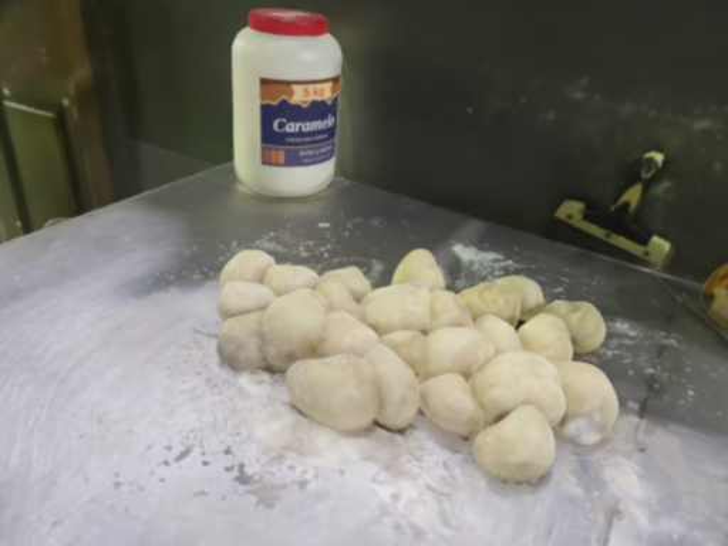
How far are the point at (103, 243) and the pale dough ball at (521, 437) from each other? approx. 22.2 inches
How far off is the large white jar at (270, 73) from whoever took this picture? approx. 31.6 inches
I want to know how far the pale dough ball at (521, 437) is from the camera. approx. 17.7 inches
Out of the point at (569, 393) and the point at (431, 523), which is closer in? the point at (431, 523)
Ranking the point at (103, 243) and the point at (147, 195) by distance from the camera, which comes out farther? the point at (147, 195)
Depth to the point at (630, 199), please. approx. 29.3 inches
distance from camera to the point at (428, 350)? approx. 21.2 inches
